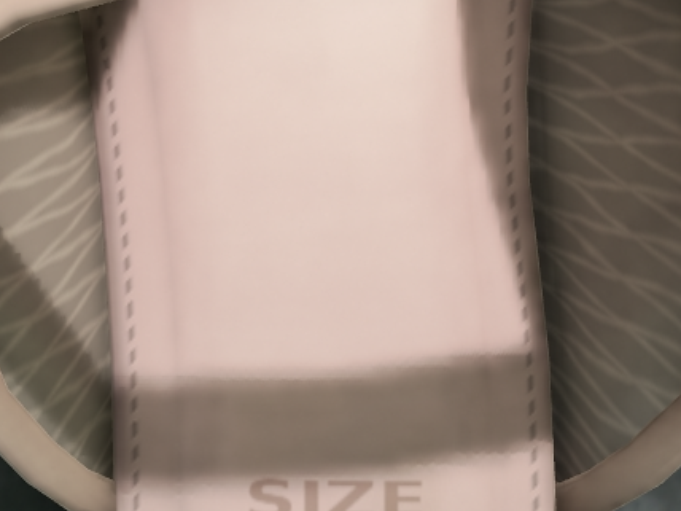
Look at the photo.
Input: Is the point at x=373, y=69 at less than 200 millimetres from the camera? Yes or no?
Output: yes
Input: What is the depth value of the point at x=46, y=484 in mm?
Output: 88 millimetres
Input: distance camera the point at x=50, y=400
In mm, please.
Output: 89 millimetres
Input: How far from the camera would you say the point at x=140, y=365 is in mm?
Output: 102 millimetres
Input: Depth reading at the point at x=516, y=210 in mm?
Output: 108 millimetres
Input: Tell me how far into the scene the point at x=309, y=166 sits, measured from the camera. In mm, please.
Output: 103 millimetres
